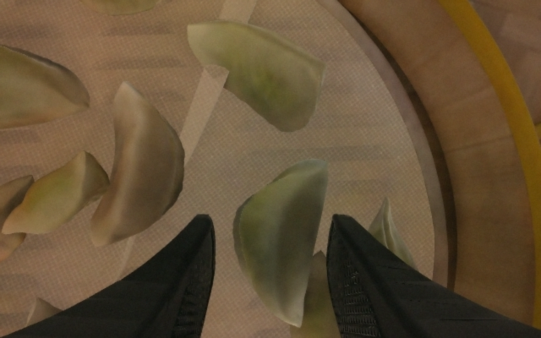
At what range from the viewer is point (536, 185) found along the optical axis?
0.103 metres

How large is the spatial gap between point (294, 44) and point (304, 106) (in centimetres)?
2.9

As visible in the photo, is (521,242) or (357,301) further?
(521,242)

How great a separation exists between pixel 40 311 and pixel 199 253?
7.7cm

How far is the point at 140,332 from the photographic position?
0.181 feet

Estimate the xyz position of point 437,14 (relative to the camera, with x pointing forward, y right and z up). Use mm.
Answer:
(114, 54, 50)

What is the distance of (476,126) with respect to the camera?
0.123m

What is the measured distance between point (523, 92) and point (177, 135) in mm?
153

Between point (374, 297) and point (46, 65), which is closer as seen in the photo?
point (374, 297)

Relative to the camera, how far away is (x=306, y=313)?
131 mm

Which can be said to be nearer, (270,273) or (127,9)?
(270,273)

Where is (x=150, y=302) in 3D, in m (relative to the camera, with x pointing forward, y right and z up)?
(0.067, -0.022, -0.025)

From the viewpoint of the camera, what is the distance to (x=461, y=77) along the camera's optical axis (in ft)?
0.396

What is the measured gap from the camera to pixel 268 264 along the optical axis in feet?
0.360

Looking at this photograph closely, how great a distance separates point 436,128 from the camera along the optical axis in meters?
0.147

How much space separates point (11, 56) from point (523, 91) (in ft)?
0.674

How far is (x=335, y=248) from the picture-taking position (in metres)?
0.108
